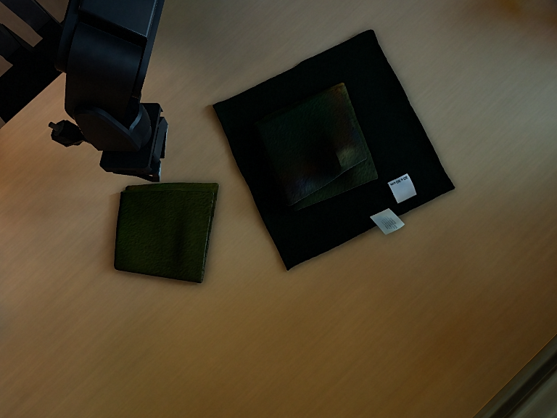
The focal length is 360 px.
will need to grip the folded green towel at [166, 226], how wide is it
[cm] Don't use digits. Answer: Sixteen centimetres.
Can you tell how far the folded green towel at [166, 226] is from the camera, in cm? Don't use digits. Answer: Sixty centimetres.
